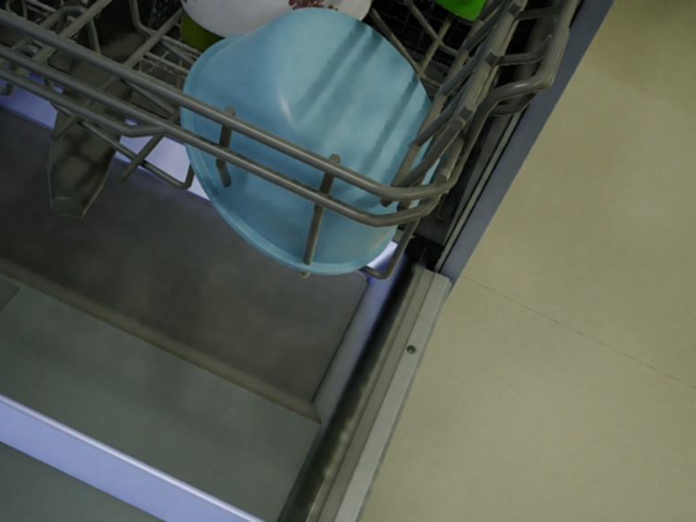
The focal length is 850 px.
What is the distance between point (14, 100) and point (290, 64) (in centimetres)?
62.3

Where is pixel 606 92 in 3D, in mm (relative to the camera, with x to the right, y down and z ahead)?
(441, -287, 1450)

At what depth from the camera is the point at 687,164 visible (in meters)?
1.37

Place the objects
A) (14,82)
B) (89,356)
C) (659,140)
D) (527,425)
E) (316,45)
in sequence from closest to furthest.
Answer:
(14,82), (316,45), (89,356), (527,425), (659,140)

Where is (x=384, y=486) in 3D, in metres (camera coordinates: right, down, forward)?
(0.037, 0.229, 0.866)

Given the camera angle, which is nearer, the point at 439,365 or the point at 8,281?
the point at 8,281

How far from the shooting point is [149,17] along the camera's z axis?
0.49 m

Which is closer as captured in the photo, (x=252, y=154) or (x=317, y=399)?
(x=252, y=154)

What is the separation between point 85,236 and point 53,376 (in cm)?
16.1

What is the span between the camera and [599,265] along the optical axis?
3.817 ft

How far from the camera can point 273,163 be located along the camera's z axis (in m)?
0.31

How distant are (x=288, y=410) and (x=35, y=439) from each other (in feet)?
0.63

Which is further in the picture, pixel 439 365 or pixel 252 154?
pixel 439 365

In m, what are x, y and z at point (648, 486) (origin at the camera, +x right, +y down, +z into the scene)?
(0.336, 0.252, 0.949)

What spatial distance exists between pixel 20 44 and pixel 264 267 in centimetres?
42.7

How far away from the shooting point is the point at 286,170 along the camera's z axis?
1.028 ft

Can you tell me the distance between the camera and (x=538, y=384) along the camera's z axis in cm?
100.3

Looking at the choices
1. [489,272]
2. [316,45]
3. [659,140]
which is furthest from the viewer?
[659,140]

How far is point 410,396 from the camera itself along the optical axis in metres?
0.94

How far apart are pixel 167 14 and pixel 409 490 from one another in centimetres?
58.4

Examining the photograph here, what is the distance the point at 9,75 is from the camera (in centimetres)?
30.0

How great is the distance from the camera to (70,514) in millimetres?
608

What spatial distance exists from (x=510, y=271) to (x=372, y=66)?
2.618 ft
